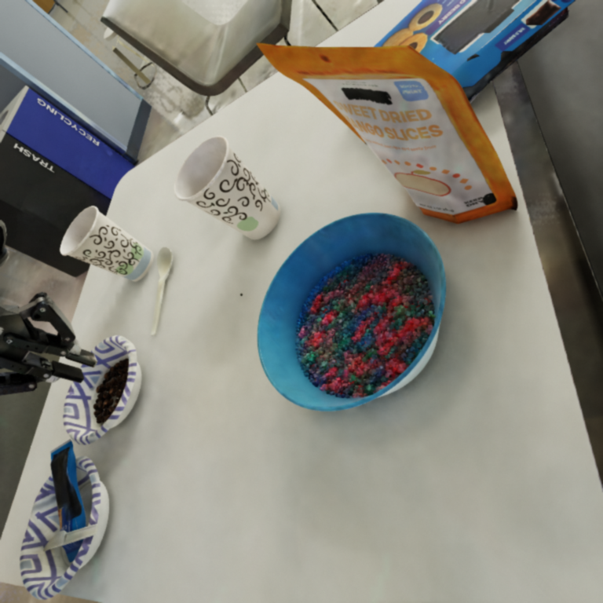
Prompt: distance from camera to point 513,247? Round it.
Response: Depth: 35 centimetres.

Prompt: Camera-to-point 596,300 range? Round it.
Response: That's 98 centimetres.

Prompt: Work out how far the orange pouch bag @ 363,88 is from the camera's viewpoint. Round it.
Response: Maybe 30 centimetres.

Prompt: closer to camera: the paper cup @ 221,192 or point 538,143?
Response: The paper cup @ 221,192 is the nearer one.

